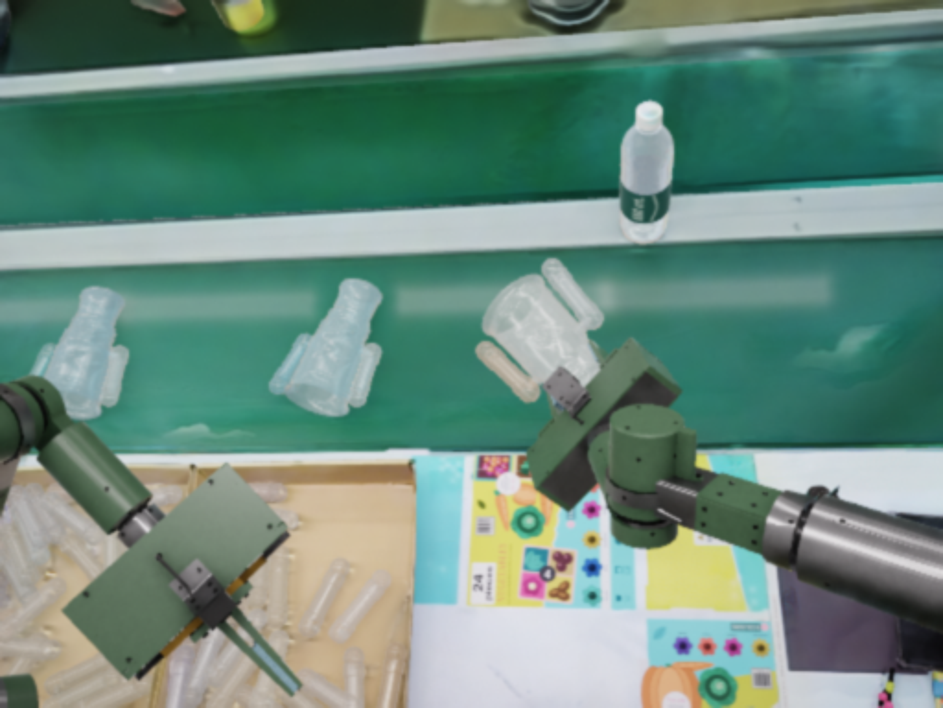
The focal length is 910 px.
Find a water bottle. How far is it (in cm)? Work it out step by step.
Location: (641, 200)
Edge pixels: (620, 181), (671, 183)
Span in pixels = √((671 - 620)² + (183 - 181)²) = 51 px
Physical span ≈ 6.4 cm
Distance from the camera = focal length · physical span / span in pixels = 910 · 6.4 / 51 = 114.2 cm
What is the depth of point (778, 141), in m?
1.329
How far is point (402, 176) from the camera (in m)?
1.394
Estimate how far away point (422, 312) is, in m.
1.263
